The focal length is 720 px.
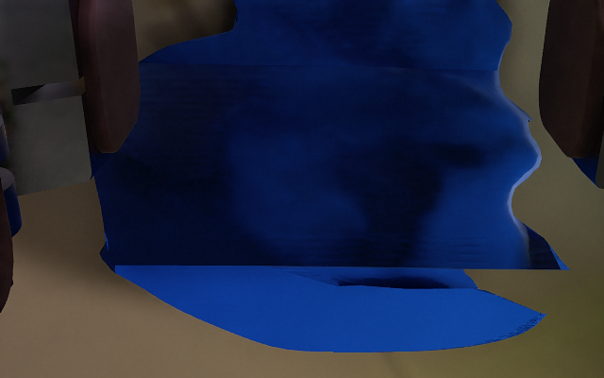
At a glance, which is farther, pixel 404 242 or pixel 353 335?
pixel 353 335

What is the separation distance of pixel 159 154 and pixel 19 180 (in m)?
0.050

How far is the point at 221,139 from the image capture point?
0.164m

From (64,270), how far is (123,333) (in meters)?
0.031

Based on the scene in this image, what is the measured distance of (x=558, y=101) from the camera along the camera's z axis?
0.432 feet

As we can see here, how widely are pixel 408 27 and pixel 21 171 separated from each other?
0.351 ft

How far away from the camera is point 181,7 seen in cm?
20.9

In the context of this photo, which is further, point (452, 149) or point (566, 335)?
point (566, 335)

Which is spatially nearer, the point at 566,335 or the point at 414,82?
the point at 414,82

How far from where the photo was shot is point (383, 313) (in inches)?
7.50

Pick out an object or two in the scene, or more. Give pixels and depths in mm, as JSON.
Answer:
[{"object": "blue cloth", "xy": [270, 190], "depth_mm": 159}]

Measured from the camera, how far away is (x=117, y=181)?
0.168m

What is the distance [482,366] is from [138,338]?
12.6 cm

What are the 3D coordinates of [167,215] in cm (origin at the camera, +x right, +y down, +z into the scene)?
(-3.0, 0.6, 16.2)

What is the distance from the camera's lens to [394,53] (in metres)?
0.184

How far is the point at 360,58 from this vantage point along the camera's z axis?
183mm

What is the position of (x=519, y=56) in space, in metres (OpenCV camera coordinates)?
(0.066, -0.040, 0.217)

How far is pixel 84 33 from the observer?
0.115 meters
